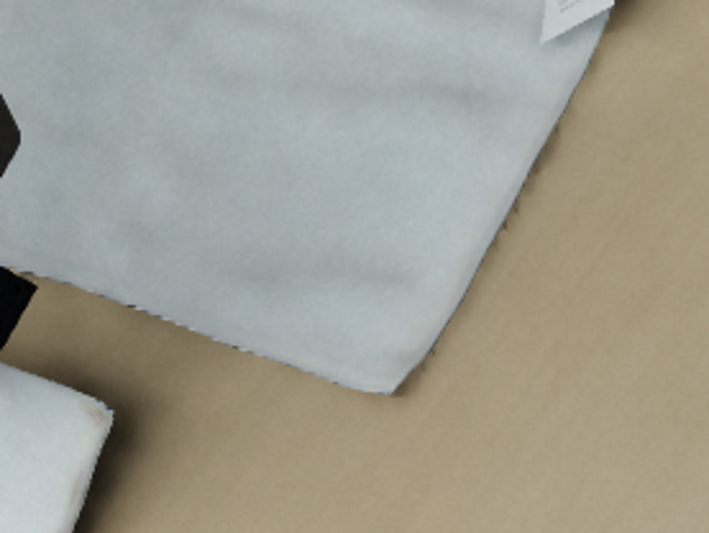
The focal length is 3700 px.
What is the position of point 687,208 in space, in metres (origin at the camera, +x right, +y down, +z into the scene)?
(0.128, -0.022, 1.421)

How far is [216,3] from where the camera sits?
1495mm

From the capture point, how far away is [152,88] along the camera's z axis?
1.482 meters

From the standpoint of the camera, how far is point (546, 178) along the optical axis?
1.438 meters

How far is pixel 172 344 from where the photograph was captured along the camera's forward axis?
1.433 metres

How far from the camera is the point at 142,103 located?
1480 mm

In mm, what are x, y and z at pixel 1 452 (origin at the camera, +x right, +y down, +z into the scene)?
(-132, 69, 1380)

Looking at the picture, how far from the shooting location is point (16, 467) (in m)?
1.377

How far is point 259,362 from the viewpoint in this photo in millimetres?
1423

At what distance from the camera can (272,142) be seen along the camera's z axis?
1.463 metres

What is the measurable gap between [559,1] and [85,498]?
10.62 inches

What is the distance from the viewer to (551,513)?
1374mm

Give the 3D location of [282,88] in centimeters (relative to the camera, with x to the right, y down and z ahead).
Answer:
(-2.8, -7.1, 147.1)
